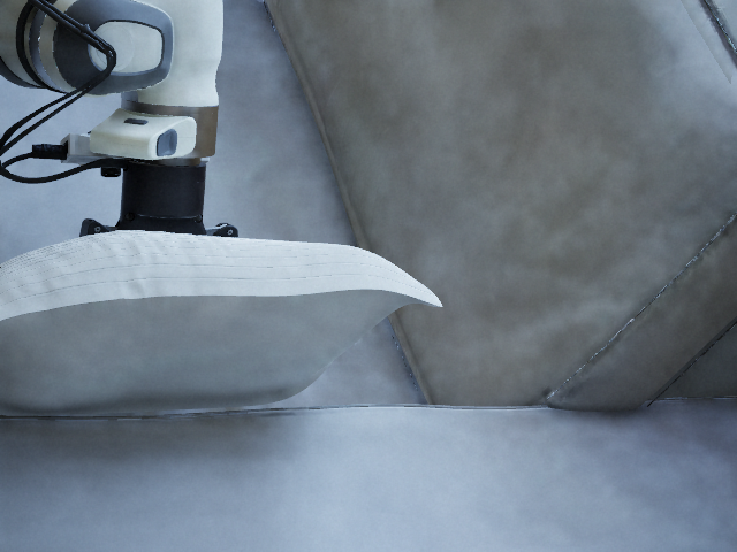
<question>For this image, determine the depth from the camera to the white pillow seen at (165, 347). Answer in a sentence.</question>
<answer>Relative to the camera, the white pillow seen at (165, 347) sits at a depth of 2.24 m.</answer>
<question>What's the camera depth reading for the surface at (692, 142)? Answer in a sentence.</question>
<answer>The distance from the camera to the surface at (692, 142) is 2.39 m.</answer>
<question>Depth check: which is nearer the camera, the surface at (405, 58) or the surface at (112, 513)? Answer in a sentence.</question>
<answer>In the comparison between the surface at (405, 58) and the surface at (112, 513), the closer to the camera is the surface at (112, 513).</answer>
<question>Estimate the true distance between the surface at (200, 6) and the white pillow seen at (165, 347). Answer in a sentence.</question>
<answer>Measured in 3D, the distance from the surface at (200, 6) to the white pillow seen at (165, 347) is 0.34 m.</answer>
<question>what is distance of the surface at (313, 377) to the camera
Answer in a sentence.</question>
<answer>In this image, the depth of the surface at (313, 377) is roughly 2.42 m.</answer>
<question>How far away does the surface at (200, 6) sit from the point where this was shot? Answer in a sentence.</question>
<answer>In camera coordinates, the surface at (200, 6) has a depth of 2.39 m.</answer>
